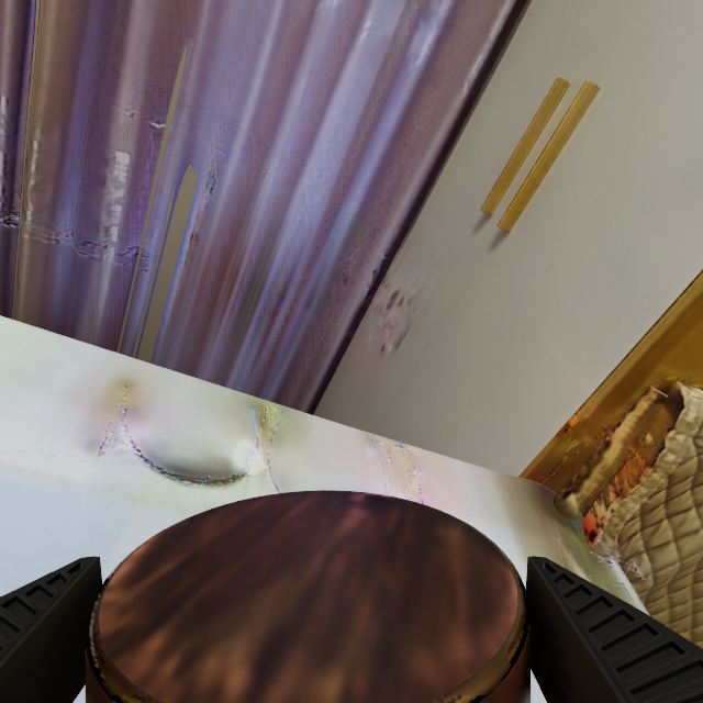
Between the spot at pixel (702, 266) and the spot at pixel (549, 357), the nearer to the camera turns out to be the spot at pixel (702, 266).
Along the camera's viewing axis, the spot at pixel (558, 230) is 24 inches out.
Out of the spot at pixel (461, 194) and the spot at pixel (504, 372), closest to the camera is the spot at pixel (504, 372).
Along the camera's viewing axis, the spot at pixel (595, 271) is 20 inches out.
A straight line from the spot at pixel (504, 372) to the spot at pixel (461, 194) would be 18 inches long.
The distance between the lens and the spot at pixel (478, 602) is 4 inches.
